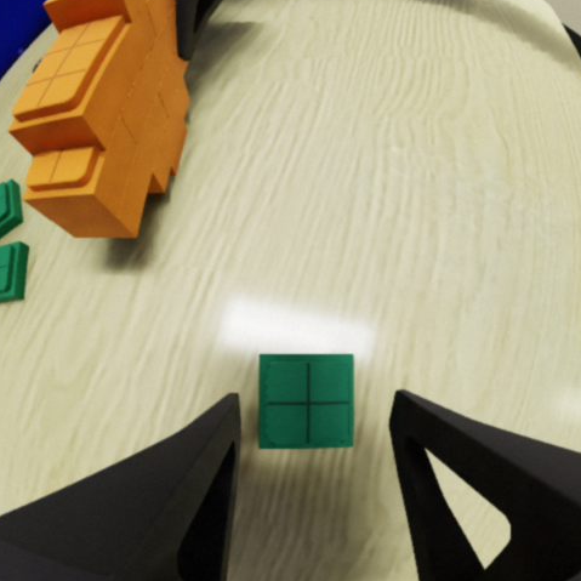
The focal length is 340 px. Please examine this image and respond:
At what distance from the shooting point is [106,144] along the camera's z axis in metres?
0.092

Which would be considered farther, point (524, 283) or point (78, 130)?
point (524, 283)

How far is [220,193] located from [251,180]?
0.018 m

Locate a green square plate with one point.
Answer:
(297, 410)

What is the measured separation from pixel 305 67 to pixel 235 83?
0.154 ft

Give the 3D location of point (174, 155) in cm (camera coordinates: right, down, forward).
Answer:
(-5.9, -7.0, 15.9)

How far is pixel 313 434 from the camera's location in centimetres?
9.9

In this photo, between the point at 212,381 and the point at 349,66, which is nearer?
the point at 212,381

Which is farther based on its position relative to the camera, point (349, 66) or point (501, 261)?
point (349, 66)

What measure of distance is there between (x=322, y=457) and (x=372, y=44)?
0.270m

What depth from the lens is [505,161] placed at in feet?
0.600

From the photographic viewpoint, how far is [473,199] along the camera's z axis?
173 mm

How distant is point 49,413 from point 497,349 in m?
0.235

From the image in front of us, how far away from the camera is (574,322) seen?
159 mm

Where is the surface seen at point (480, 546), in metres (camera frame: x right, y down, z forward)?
(0.106, 0.136, 0.127)

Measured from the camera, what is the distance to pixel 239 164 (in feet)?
0.559

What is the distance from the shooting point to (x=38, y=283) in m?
0.150

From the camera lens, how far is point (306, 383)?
103mm
